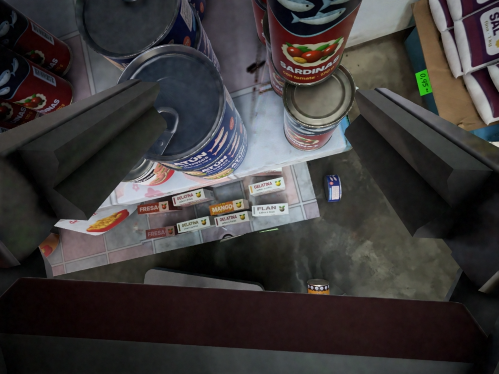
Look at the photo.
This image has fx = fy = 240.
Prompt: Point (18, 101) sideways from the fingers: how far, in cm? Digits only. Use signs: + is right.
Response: -27.1

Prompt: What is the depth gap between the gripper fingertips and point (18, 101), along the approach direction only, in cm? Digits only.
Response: 14.7

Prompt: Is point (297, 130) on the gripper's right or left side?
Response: right

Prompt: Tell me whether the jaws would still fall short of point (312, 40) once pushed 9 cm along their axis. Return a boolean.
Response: False

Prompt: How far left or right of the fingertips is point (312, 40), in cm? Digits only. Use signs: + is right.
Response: 3.0

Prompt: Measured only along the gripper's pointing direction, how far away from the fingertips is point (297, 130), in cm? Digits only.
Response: 8.4

